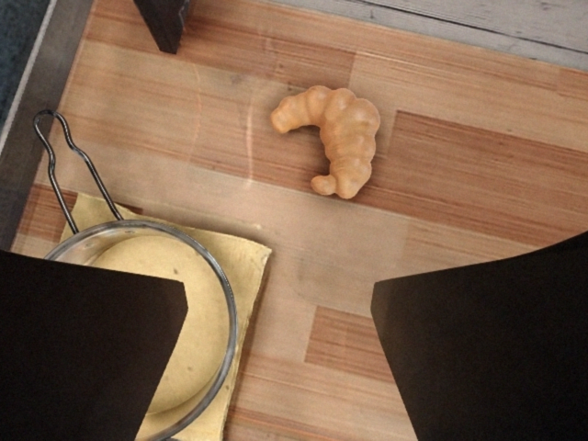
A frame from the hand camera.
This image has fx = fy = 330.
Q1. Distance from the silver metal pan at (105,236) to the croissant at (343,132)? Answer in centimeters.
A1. Around 12.6 centimeters

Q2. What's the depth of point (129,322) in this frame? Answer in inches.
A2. Around 2.7 inches

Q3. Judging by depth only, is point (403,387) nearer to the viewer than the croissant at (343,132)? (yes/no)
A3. Yes

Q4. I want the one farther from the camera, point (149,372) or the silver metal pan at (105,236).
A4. The silver metal pan at (105,236)

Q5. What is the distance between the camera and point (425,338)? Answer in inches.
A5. Around 2.7 inches

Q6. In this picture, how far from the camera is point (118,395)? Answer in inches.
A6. Around 2.6 inches

